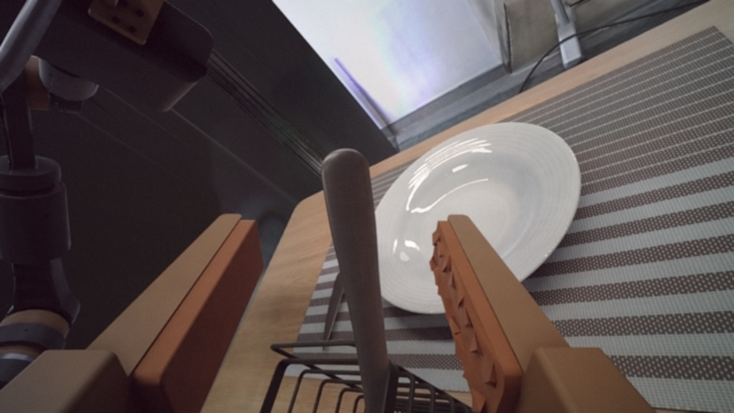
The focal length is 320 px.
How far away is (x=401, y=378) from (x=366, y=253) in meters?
0.194

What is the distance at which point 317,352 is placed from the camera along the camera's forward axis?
0.354 m

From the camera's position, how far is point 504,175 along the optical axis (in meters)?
0.312

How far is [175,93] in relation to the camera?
244 millimetres

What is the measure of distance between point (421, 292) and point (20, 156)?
16.66 inches

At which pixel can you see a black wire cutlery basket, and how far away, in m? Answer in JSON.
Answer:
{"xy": [292, 358], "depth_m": 0.173}

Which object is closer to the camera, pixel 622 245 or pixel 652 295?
pixel 652 295

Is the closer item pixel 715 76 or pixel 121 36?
pixel 121 36

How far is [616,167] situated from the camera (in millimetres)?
257

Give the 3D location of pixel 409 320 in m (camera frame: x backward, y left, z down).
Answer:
(-0.299, -0.039, 0.107)

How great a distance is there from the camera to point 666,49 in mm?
295

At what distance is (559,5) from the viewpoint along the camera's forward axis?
1423 mm

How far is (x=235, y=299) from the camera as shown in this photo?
54mm

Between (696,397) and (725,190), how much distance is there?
12.9 cm

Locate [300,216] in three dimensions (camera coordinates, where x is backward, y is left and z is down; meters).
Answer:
(-0.621, 0.129, 0.019)

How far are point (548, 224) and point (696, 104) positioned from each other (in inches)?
6.07

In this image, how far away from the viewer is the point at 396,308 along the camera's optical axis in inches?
12.50

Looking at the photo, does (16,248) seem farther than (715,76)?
Yes
